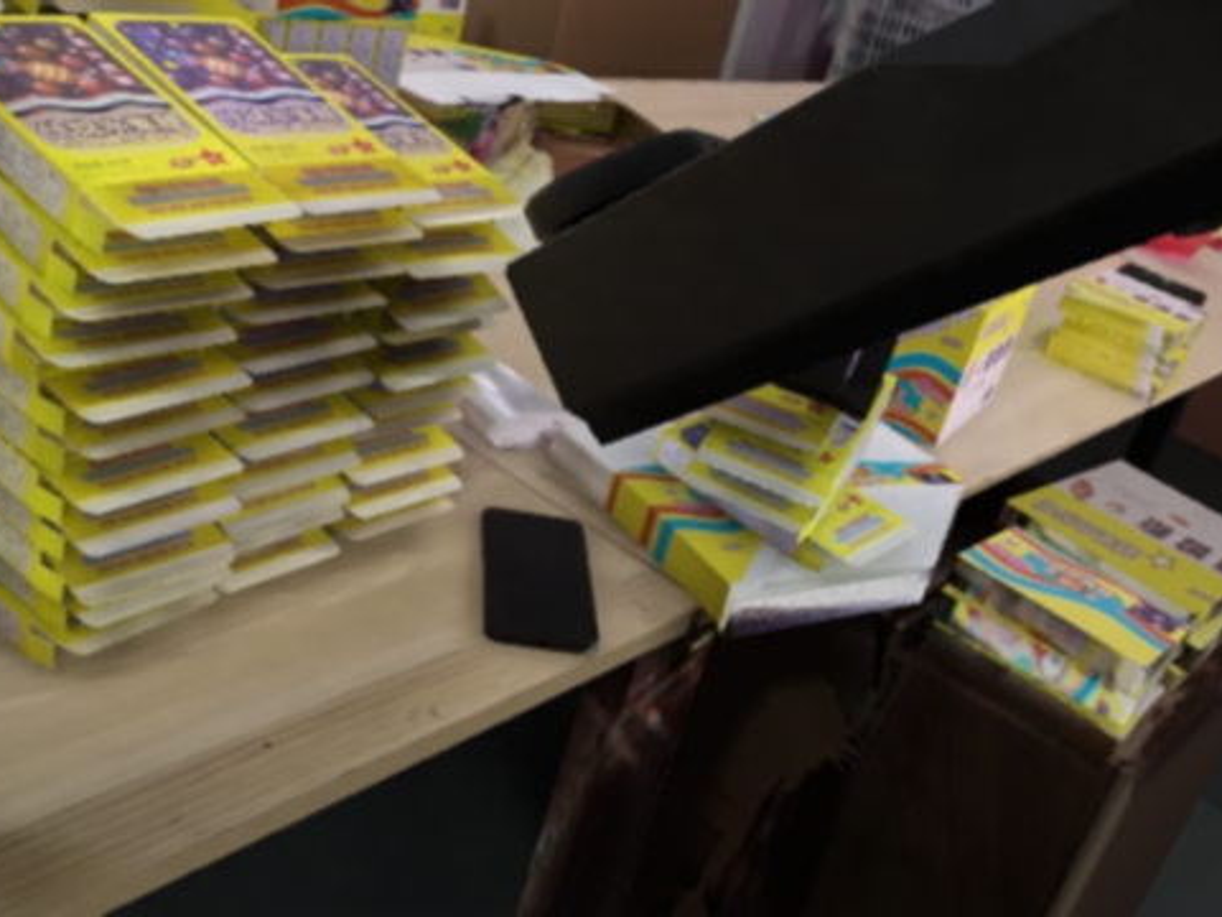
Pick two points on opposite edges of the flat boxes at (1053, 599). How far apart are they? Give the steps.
Real span: about 20.8 cm
Opposite edges: (967, 550), (1167, 664)
Apparent span = sqrt((1167 - 967)^2 + (664 - 550)^2) = 230 px
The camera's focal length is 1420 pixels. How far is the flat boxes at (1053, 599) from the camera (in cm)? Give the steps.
Distance from the camera = focal length * real span / apparent span = 1420 * 20.8 / 230 = 128.4 cm
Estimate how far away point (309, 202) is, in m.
0.713
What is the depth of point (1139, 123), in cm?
39.6
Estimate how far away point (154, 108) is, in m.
0.715
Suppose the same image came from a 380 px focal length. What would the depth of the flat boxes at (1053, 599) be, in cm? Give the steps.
Distance from the camera = focal length * real span / apparent span = 380 * 20.8 / 230 = 34.4 cm
